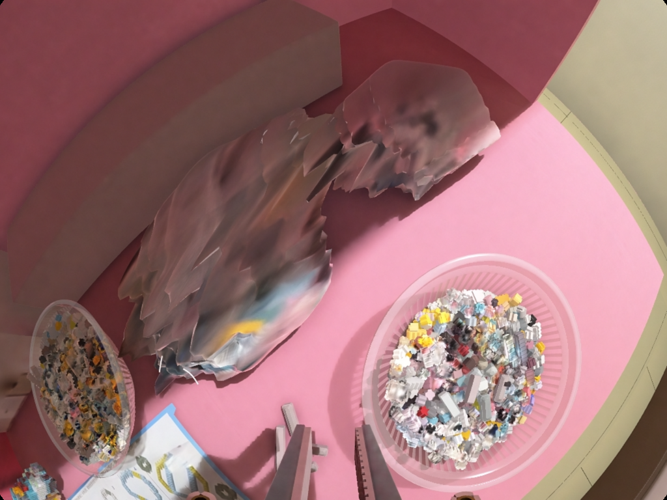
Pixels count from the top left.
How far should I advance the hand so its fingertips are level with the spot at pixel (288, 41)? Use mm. about 45 millimeters
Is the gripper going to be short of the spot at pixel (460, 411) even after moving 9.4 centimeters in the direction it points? no
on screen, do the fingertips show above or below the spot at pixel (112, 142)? below
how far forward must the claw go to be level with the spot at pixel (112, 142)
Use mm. about 41 millimeters
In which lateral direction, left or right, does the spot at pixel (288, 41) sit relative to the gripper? left
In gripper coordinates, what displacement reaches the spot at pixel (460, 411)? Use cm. right by 8.7 centimeters, then down by 1.4 centimeters, then forward by 4.8 centimeters
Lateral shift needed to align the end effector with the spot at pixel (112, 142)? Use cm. left by 17.7 centimeters
